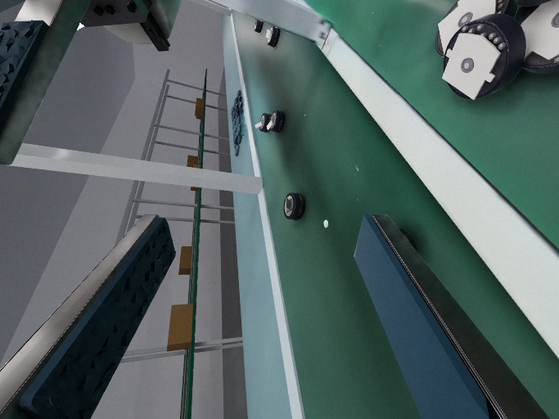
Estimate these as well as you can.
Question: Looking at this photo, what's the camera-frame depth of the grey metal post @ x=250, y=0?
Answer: ~34.5cm

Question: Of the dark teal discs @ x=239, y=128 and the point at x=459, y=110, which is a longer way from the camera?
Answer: the dark teal discs @ x=239, y=128

